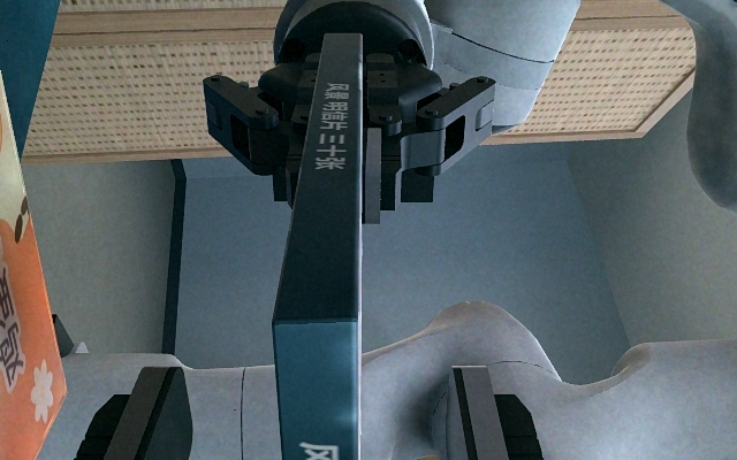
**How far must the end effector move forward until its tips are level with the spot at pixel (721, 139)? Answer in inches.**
13.9in

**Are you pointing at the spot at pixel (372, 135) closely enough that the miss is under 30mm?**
Yep

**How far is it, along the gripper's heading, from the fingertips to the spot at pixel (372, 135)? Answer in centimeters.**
13.7cm

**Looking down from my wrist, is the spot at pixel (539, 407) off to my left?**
Nope

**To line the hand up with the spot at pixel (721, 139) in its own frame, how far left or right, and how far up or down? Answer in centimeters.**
Right by 25.2cm, down by 9.4cm

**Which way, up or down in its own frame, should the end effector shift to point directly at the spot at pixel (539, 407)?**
Down

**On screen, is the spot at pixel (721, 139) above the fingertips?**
Yep

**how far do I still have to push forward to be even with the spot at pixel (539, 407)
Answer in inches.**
9.8in

